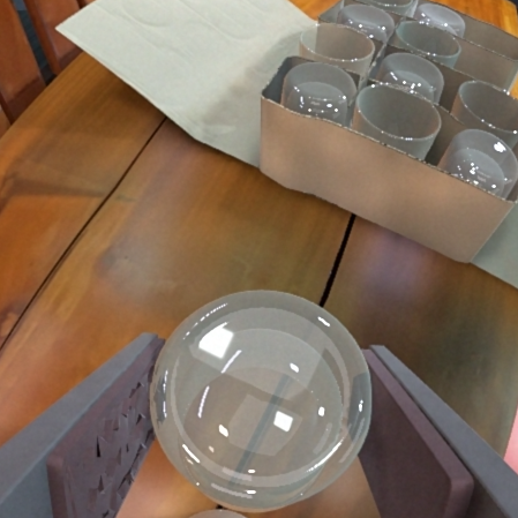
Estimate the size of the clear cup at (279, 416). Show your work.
Physical size ≈ 4.0 cm
Opposite edges: (183, 321), (339, 476)
Apparent size = √((339 - 183)² + (476 - 321)²) = 220 px
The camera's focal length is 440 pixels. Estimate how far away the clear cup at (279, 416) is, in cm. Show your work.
Depth = focal length × physical size / apparent size = 440 × 4.0 / 220 = 8.0 cm
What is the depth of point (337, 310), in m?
0.24
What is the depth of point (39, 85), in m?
0.34
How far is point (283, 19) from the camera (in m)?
0.34
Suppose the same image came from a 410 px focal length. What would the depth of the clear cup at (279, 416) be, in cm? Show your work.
Depth = focal length × physical size / apparent size = 410 × 4.0 / 220 = 7.5 cm
